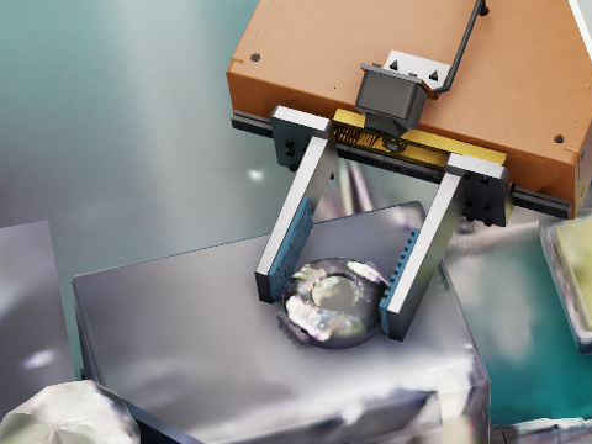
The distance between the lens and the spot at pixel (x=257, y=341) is 122.0 centimeters.
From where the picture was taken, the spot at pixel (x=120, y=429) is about 112.3 centimeters away.
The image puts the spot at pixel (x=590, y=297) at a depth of 134.1 centimeters.
